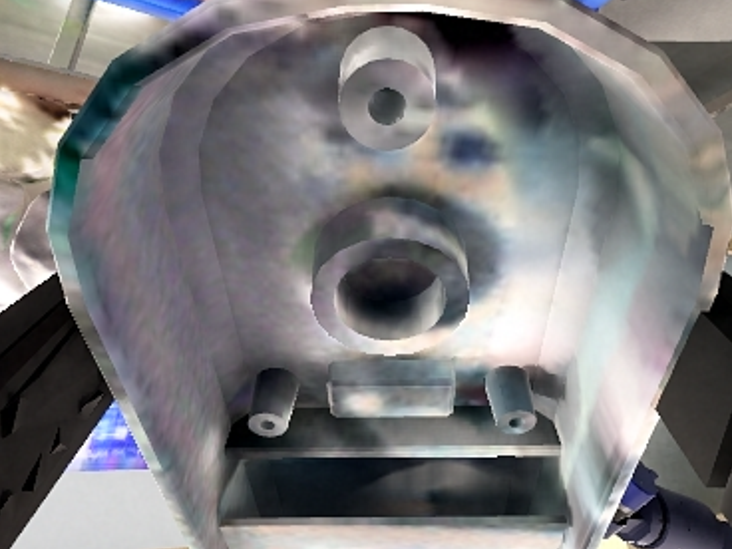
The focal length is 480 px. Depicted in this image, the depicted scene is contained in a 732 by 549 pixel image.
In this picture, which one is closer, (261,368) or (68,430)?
(68,430)

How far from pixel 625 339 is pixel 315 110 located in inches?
1.94

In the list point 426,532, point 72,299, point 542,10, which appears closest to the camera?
point 542,10

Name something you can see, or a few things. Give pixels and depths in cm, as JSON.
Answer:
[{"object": "casing", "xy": [462, 347], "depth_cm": 8.6}]

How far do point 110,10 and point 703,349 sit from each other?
1540 millimetres

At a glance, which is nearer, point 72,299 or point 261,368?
point 72,299

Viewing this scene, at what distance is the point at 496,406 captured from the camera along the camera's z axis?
8.6 centimetres

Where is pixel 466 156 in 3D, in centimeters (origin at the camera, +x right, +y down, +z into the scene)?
(1.4, -1.6, 6.2)

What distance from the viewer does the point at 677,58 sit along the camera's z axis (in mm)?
1311

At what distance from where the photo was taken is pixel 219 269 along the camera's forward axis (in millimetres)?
76

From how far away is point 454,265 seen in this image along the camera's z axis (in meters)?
0.063

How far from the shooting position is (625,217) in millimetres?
59

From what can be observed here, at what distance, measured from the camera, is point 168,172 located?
6.2 centimetres

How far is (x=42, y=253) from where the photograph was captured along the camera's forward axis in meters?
0.375

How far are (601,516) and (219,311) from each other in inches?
2.59

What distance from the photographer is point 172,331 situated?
0.070 metres

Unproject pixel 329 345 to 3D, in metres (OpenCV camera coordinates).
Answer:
(-0.006, 0.011, 0.087)

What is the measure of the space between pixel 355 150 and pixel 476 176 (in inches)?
0.66
